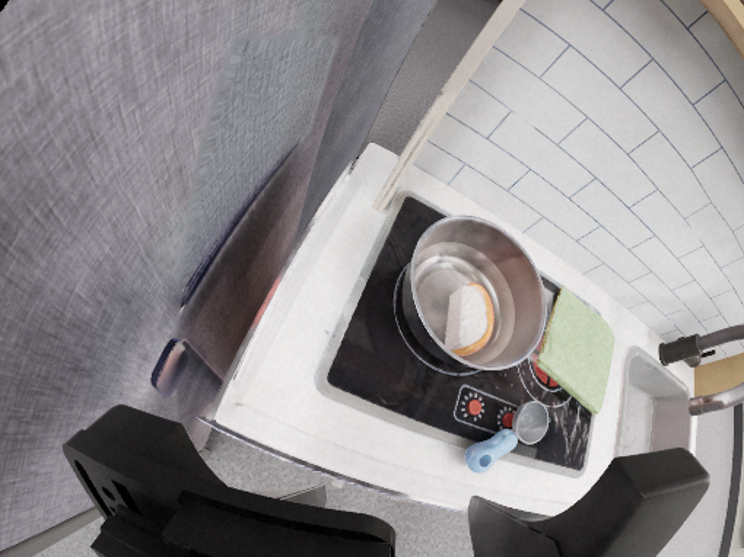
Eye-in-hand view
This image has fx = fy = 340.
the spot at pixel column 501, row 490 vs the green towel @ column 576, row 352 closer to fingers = the spot at pixel column 501, row 490
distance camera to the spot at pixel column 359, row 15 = 270 millimeters
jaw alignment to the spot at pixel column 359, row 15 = 55 millimeters left / 333 millimeters up
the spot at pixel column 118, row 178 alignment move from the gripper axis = 124 millimeters left / 150 millimeters up
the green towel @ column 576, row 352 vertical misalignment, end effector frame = 14 millimeters down
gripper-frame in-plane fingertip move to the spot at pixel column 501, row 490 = 79 millimeters right / 96 millimeters down
